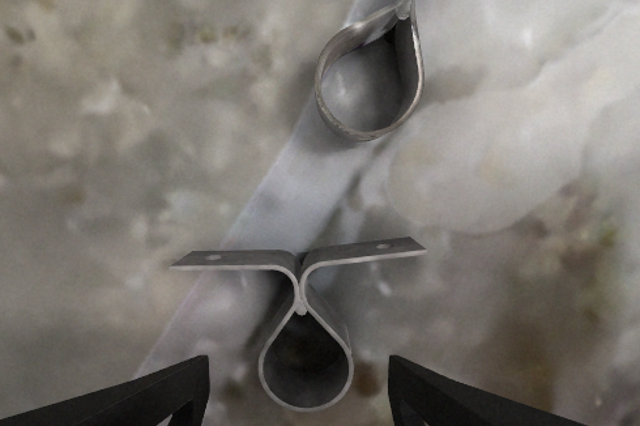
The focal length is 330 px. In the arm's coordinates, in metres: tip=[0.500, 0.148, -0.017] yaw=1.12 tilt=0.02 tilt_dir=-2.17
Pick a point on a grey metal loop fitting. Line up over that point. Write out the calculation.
Grey metal loop fitting: pixel (358, 33)
Going straight down, the gripper lands at: (304, 317)
Offset right in the picture ≈ 0.020 m
Offset up in the picture ≈ 0.114 m
Picture right, in the arm's axes = (cos(yaw), sin(yaw)) = (cos(1.12), sin(1.12)) = (0.436, 0.900)
Picture up, in the arm's axes = (-sin(yaw), cos(yaw)) = (-0.900, 0.436)
Move = offset right · picture right + offset up · picture up = 0.020 · (0.436, 0.900) + 0.114 · (-0.900, 0.436) = (-0.094, 0.068) m
Goal = tip + move = (0.500, 0.148) + (-0.094, 0.068) = (0.406, 0.216) m
Distance to move = √((-0.094)² + 0.068²) = 0.116 m
Lined up before the move (within 0.02 m)? 0.116 ≥ 0.02, so no
